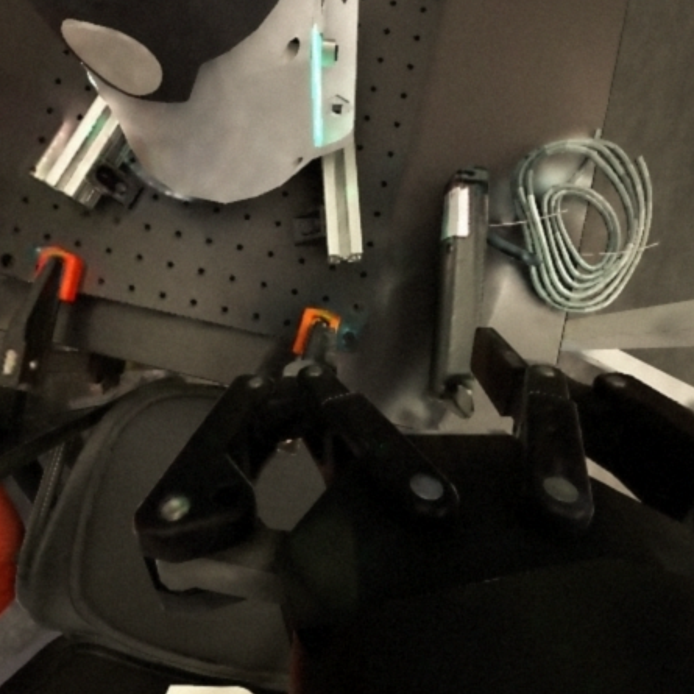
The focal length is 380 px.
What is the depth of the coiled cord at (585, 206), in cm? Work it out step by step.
Real span ≈ 13.7 cm
Edge pixels: (569, 139), (608, 304)
Span in pixels = √((608 - 569)² + (304 - 139)²) = 170 px
Depth = focal length · real span / span in pixels = 380 · 13.7 / 170 = 30.6 cm
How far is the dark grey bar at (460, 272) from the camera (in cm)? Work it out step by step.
Real span ≈ 18.1 cm
Edge pixels: (449, 409), (469, 165)
Span in pixels = √((469 - 449)² + (409 - 165)²) = 245 px
Depth = focal length · real span / span in pixels = 380 · 18.1 / 245 = 28.1 cm
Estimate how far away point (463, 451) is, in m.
0.093
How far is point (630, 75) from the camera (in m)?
1.112
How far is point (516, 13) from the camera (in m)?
0.330
